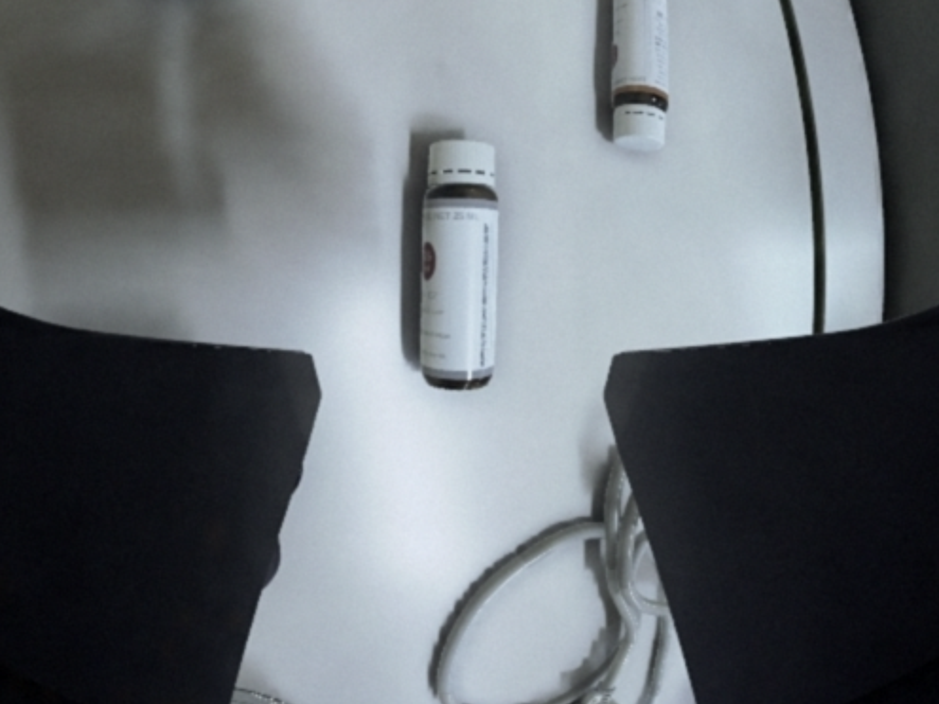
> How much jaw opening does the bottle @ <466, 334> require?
Something like 2.3 cm.
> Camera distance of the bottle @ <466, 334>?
I'd say 14.9 cm.
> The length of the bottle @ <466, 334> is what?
I'd put the bottle @ <466, 334> at 6.3 cm.
